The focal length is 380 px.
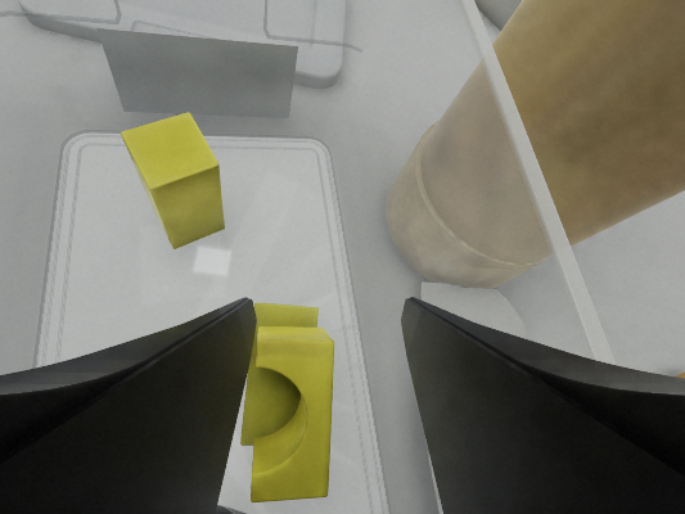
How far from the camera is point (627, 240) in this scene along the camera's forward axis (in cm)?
28.2

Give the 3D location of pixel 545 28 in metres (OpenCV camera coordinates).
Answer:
(0.060, -0.068, 0.116)

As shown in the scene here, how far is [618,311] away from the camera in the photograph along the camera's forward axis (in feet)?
0.838

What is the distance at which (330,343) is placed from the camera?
14.4 cm

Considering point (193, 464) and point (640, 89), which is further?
point (640, 89)

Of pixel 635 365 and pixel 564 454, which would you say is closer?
pixel 564 454

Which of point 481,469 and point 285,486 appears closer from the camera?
point 481,469

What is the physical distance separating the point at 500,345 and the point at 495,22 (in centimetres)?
36.9

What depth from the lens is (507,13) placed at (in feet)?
1.074

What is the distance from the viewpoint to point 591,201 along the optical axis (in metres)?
0.136

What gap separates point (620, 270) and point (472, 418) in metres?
0.264

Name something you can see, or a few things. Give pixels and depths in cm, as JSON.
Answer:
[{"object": "yellow notched block", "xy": [309, 361], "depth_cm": 14.2}]

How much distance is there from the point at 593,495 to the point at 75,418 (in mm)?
52

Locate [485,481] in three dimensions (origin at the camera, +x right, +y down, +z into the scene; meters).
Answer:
(0.023, 0.037, 0.063)

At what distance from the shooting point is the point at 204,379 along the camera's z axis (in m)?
0.073

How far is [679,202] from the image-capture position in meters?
0.313

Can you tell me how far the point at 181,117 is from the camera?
0.505 feet

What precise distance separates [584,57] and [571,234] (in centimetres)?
7.3
